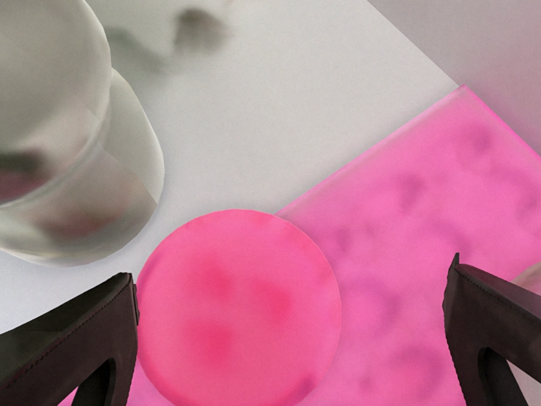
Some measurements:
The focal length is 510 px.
what is distance of the point at x=132, y=128 to the camera
I need it in cm. No need to be exact. -> about 13cm
How much is the distance from the point at x=91, y=117 to the point at x=425, y=167? I need it in cm. No need to be exact. -> about 10cm
Can you tell how far the point at x=270, y=229 is from the camera? I need it in cm. No need to be exact. -> about 14cm
Find the distance between the point at x=482, y=196 and the camera. I need it in cm. No need to be exact. -> about 15cm
what depth is the point at x=91, y=117 at
I need it in cm. No need to be exact. -> about 10cm
I need to know if the point at x=425, y=167 is closer than 6cm to the camera. -> no
How far is it from the point at x=132, y=128 over to the point at x=412, y=208? I need it in cm. No need to be exact. -> about 8cm
distance camera the point at x=412, y=208
I need it in cm. No need to be exact. -> about 15cm
